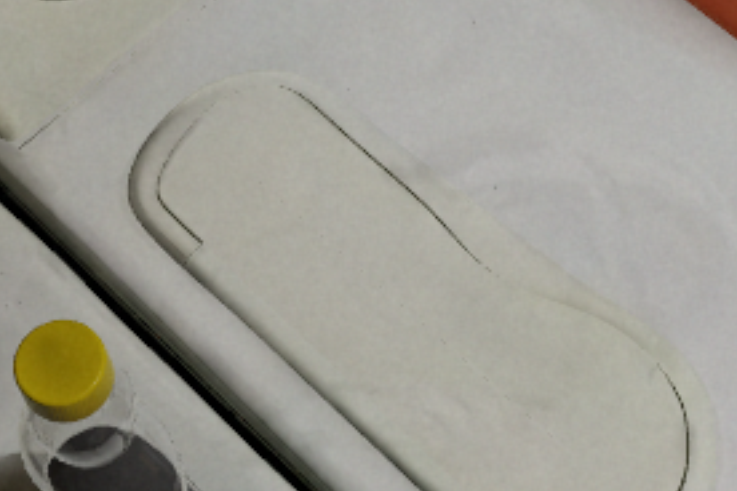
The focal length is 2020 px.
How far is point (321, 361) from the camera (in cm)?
96.6
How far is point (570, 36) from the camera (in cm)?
103.6
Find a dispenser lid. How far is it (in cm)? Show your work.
Position in the image: (567, 460)
Edges: (350, 423), (472, 257)
Apparent size = sqrt((472 - 350)^2 + (423 - 257)^2) = 206 px
Real size ≈ 10.2 cm
Distance from the camera = focal length * real size / apparent size = 2020 * 10.2 / 206 = 100.0 cm
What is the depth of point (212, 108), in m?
1.029
